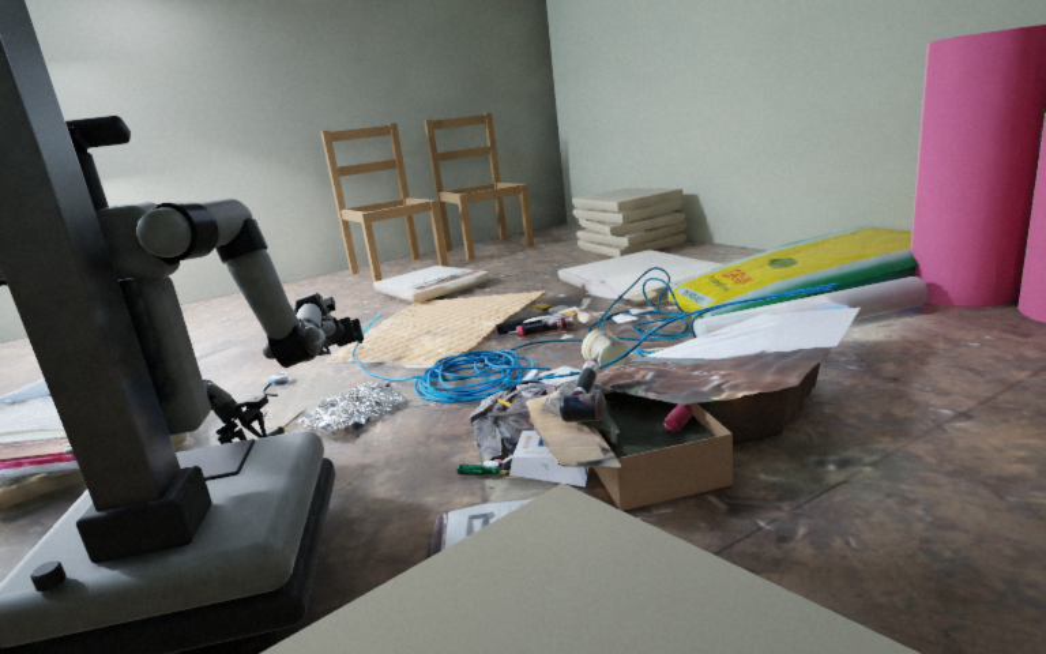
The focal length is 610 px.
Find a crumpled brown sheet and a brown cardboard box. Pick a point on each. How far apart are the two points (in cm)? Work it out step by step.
Crumpled brown sheet: pixel (772, 390), depth ~ 144.7 cm
Brown cardboard box: pixel (629, 481), depth ~ 128.4 cm
Gap across the image ~ 40.4 cm
Depth gap = 144.7 - 128.4 = 16.3 cm
Distance = sqrt(gap across the image**2 + depth gap**2) = sqrt(40.4**2 + 16.3**2) = 43.6 cm
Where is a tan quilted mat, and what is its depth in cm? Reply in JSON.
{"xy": [402, 346], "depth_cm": 247.0}
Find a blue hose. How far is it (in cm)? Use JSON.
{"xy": [685, 334], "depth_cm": 213.3}
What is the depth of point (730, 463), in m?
1.32
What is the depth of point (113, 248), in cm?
101.6
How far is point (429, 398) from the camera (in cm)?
192.8
